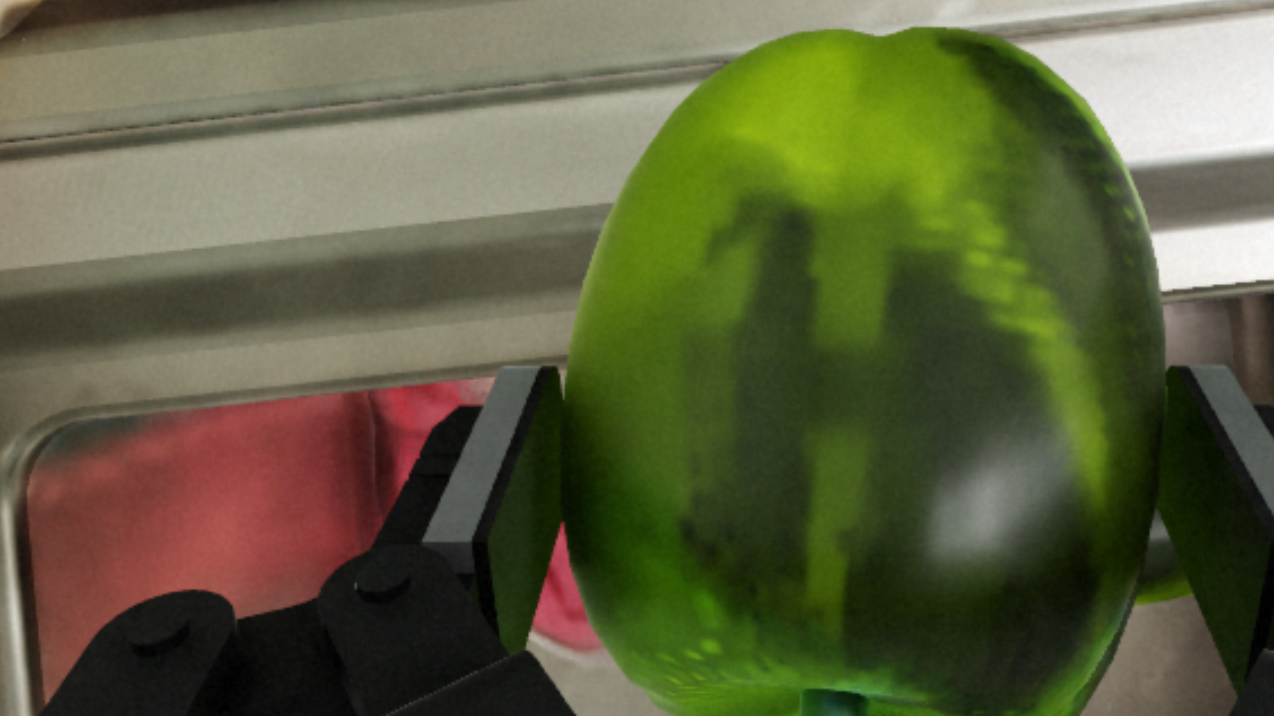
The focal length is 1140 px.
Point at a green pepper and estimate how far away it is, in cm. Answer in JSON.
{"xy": [791, 543], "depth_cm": 12.2}
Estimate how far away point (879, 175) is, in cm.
13.9
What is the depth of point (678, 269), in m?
0.136
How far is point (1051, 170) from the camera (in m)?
0.141
